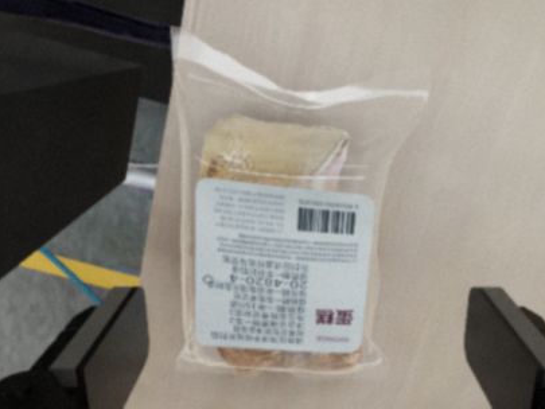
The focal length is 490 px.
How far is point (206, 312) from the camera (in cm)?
19.4
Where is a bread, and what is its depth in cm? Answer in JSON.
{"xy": [252, 273], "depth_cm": 18.7}
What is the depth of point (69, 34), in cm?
75.6
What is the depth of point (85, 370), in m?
0.094
